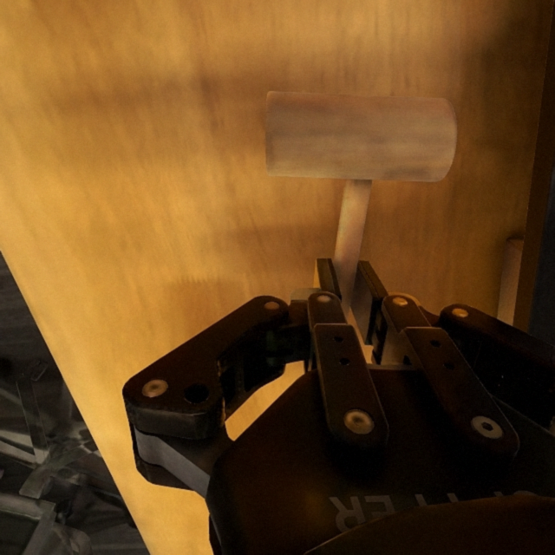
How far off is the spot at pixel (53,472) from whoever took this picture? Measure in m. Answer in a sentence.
The spot at pixel (53,472) sits 1.205 meters from the camera.
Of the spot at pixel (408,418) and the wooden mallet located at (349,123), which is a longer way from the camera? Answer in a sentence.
Checking the spot at pixel (408,418) against the wooden mallet located at (349,123), the farther from the camera turns out to be the wooden mallet located at (349,123).
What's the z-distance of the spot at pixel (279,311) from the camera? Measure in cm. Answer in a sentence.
From where the picture was taken, the spot at pixel (279,311) is about 11.6 centimeters away.
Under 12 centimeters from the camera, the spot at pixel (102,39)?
no
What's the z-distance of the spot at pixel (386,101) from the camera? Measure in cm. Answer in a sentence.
From where the picture was taken, the spot at pixel (386,101) is about 12.3 centimeters away.
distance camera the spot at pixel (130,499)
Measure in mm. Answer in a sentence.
Along the camera's viewing axis, the spot at pixel (130,499) is 322 millimeters out.
